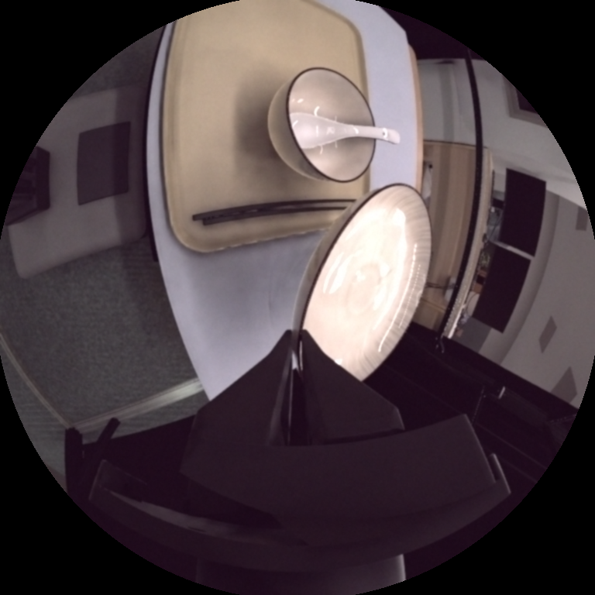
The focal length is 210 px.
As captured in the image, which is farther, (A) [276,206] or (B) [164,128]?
(A) [276,206]

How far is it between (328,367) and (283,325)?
22.7 cm

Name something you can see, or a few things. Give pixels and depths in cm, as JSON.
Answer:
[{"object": "black chopstick", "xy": [259, 205], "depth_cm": 19.1}, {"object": "white plate", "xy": [371, 294], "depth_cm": 18.1}, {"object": "white ceramic spoon", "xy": [314, 134], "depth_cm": 16.9}]

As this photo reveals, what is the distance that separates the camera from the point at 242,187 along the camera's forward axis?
0.177 m

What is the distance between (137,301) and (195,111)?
30.01 inches

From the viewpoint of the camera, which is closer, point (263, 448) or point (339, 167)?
point (263, 448)

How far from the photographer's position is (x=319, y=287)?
0.130m

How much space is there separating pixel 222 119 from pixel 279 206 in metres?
0.109

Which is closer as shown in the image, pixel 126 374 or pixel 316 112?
pixel 316 112

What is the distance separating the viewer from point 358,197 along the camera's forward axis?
0.914 feet

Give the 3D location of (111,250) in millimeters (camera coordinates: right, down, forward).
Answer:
(-644, -163, 510)

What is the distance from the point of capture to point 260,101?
0.462 feet

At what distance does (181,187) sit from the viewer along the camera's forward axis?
14.2cm

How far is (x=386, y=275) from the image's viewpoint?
7.29 inches

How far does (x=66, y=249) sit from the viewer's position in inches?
11.31

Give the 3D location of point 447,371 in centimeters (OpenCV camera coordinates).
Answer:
(93.6, 46.2, 101.2)

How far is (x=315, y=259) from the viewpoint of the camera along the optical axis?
9.7 centimetres

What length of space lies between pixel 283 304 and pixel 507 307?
6.343 ft
